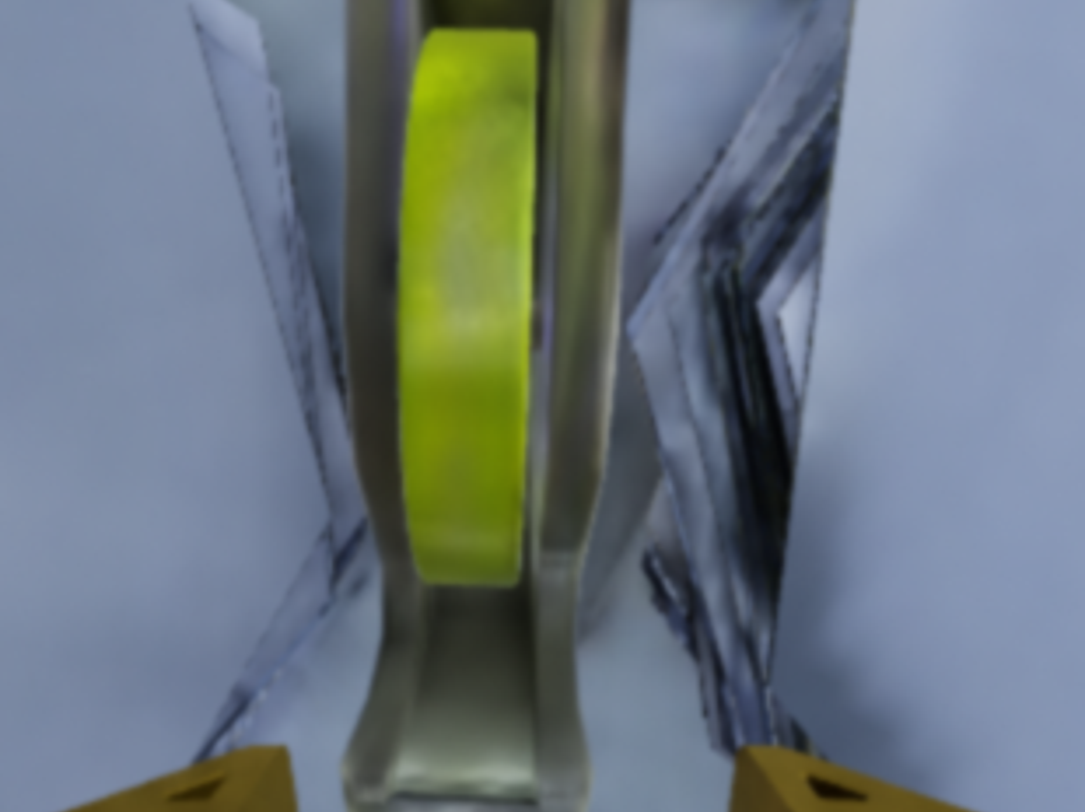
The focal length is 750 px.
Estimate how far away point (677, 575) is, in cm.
23.3
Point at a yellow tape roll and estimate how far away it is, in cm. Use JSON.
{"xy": [463, 351], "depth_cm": 12.1}
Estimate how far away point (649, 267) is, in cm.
22.1
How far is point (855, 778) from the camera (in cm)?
7.7
